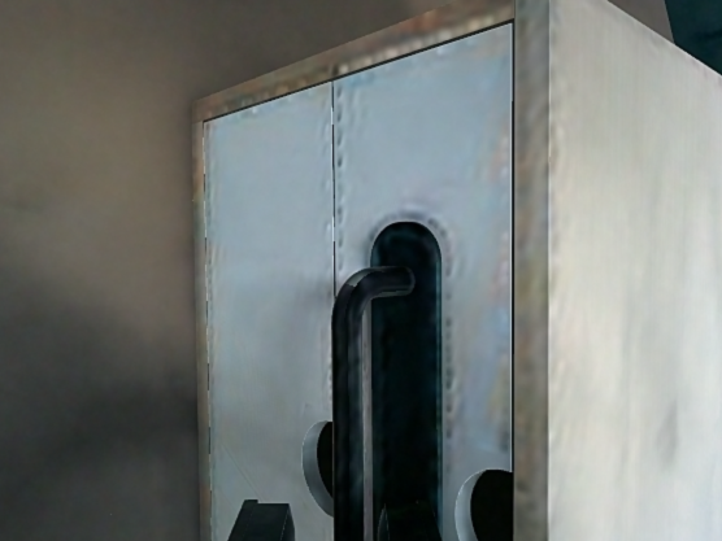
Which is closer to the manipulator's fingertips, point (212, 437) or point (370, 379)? point (370, 379)
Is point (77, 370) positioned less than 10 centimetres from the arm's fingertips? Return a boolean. false
